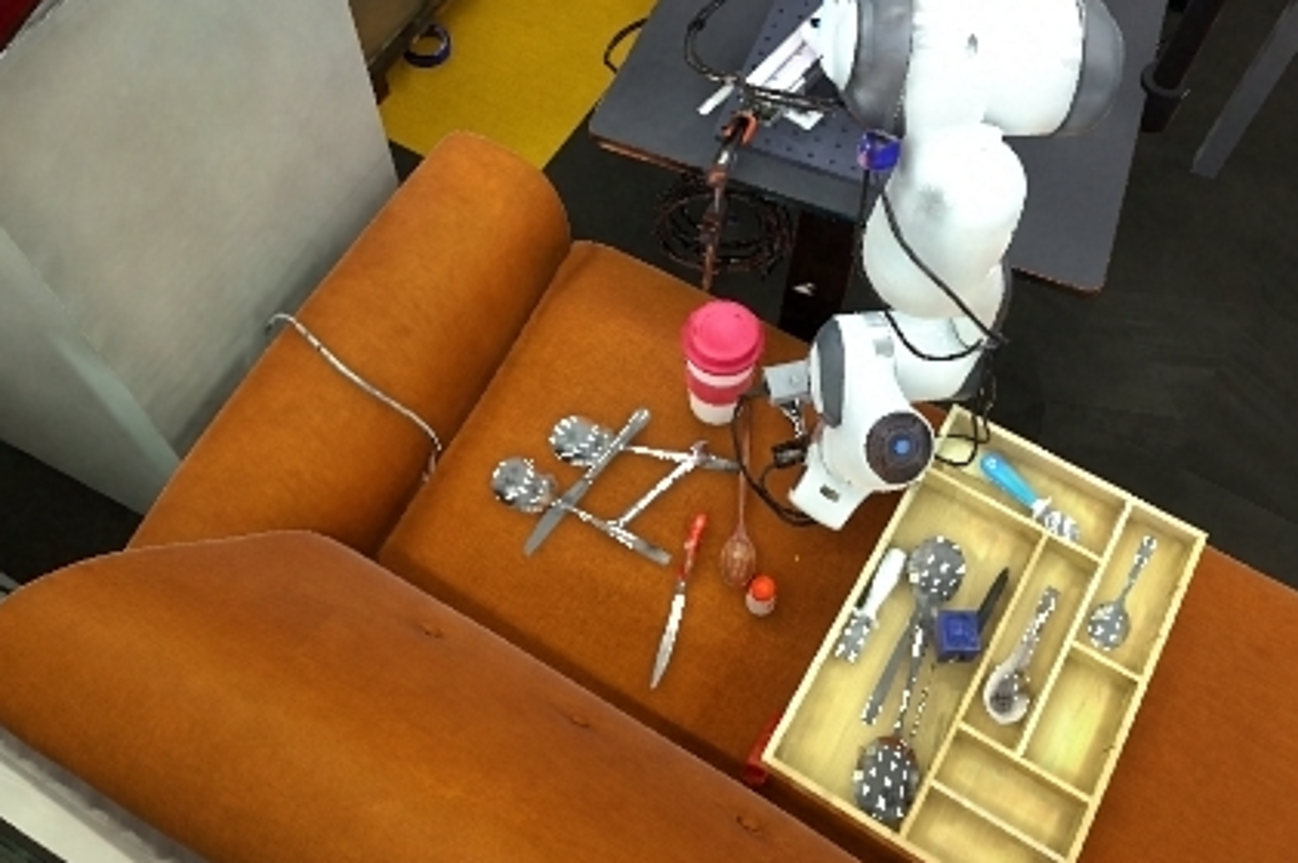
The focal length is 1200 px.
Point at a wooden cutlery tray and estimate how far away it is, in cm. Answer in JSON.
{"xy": [1006, 799], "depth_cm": 118.6}
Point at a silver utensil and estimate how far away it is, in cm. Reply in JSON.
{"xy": [886, 772], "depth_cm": 119.6}
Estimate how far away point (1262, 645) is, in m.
1.40
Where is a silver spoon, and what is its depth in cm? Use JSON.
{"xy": [516, 476], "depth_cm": 145.7}
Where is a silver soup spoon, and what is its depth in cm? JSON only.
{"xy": [1006, 679], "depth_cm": 124.1}
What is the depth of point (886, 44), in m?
0.86
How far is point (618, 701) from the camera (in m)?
1.35
